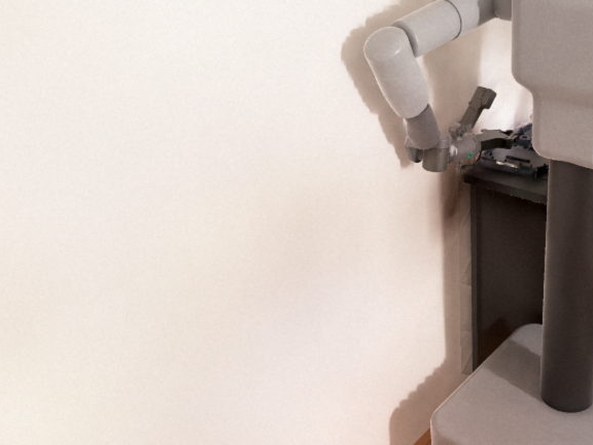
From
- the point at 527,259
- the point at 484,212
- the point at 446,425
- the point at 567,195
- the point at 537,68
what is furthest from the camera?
the point at 527,259

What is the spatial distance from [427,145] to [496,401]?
74.0 centimetres

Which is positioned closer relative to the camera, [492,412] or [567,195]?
[567,195]

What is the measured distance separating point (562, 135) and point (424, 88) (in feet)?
0.978

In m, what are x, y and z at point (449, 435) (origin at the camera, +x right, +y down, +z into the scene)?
(0.376, 0.523, 2.075)

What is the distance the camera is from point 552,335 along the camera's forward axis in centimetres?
199.7

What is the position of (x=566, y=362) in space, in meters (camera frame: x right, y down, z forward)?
(0.640, 0.330, 2.009)

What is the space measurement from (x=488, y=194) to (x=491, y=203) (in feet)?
0.130

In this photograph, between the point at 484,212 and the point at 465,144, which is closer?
the point at 465,144

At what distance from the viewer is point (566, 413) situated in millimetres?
2086

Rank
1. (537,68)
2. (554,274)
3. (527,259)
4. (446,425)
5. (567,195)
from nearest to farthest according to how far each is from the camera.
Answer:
(537,68) → (567,195) → (554,274) → (446,425) → (527,259)

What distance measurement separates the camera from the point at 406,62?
1.622 m

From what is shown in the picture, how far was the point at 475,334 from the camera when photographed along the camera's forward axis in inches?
95.93

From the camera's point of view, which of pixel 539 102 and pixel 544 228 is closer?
pixel 539 102

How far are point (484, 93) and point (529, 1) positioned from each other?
318mm

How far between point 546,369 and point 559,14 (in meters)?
0.900

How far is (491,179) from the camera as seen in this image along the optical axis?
2.126 metres

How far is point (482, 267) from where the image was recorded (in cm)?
233.6

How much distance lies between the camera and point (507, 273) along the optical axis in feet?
8.091

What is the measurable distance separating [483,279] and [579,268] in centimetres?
50.8

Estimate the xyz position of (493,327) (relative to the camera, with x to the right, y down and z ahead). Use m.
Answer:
(0.583, 0.309, 2.500)

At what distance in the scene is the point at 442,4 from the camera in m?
1.676

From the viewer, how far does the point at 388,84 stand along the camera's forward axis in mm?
1658
